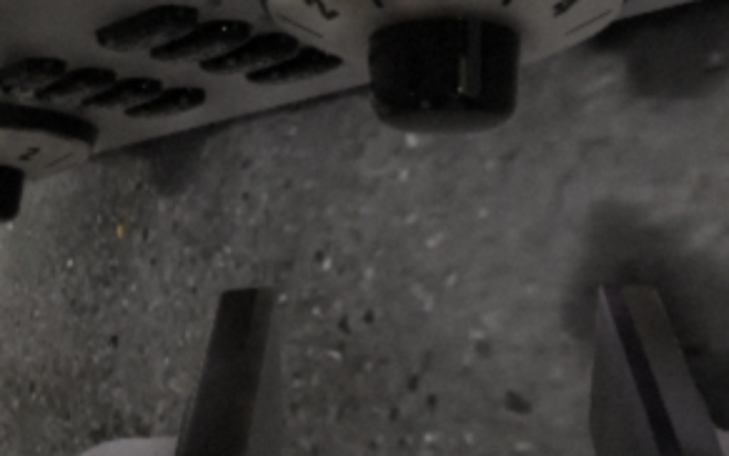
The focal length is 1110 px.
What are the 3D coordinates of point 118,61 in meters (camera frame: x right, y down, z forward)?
(-0.043, -0.029, 0.194)

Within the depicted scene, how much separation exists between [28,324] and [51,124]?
0.107 m

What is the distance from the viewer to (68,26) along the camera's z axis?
0.569ft

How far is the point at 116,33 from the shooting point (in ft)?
0.567

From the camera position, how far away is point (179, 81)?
0.208 metres

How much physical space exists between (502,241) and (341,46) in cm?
6.4

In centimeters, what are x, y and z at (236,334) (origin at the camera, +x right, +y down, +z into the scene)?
(-1.5, 1.2, 13.2)

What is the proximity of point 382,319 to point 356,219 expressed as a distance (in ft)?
0.071

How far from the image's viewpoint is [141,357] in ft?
0.916

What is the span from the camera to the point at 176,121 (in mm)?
242

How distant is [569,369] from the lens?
187 millimetres

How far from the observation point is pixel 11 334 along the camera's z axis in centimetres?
33.0

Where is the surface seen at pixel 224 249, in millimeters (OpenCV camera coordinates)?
(-32, 5, 259)

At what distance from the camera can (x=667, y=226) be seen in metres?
0.175

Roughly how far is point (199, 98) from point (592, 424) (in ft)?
0.344

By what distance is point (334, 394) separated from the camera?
227 millimetres
